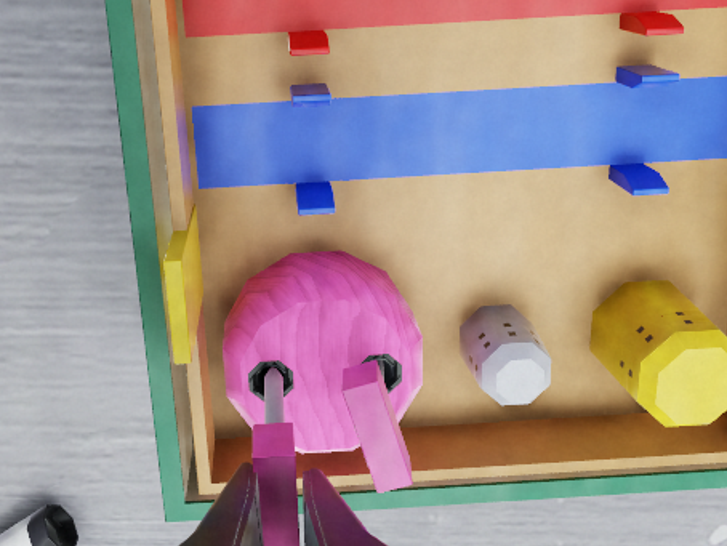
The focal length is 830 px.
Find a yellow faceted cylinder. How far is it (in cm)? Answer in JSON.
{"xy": [649, 337], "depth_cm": 18.0}
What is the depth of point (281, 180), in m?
0.189
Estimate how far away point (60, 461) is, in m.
0.284
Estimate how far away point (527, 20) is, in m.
0.179
